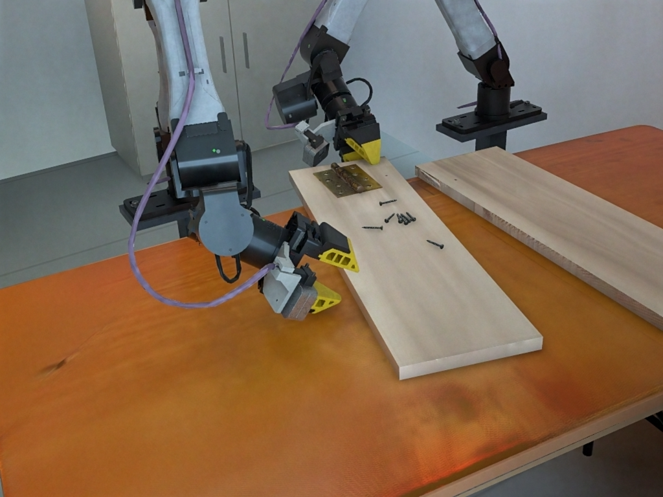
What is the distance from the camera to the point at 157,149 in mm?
1155

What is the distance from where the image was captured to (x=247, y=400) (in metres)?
0.82

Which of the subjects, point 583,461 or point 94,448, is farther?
point 583,461

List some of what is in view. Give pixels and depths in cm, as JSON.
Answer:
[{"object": "brass door hinge", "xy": [340, 176], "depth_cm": 124.4}, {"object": "wooden board", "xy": [404, 292], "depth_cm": 94.8}]

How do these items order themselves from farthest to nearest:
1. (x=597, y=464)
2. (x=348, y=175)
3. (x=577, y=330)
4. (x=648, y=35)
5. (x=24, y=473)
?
(x=648, y=35)
(x=597, y=464)
(x=348, y=175)
(x=577, y=330)
(x=24, y=473)

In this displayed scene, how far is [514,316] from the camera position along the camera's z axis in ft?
2.93

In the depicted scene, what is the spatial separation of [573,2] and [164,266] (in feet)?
5.63

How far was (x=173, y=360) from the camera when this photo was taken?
0.89m

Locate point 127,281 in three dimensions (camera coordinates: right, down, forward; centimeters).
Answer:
(-27.5, 4.5, 105.1)

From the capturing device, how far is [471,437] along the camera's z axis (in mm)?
749

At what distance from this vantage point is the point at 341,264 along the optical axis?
912 mm

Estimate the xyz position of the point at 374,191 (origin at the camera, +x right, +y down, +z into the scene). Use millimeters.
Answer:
(66, -87, 1201)

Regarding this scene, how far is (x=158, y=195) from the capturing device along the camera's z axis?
1.23 m

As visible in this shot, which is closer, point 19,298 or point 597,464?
point 19,298

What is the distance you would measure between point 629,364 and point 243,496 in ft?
1.42

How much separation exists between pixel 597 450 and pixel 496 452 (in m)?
1.14

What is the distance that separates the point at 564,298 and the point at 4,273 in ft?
7.05

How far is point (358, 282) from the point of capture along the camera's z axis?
974mm
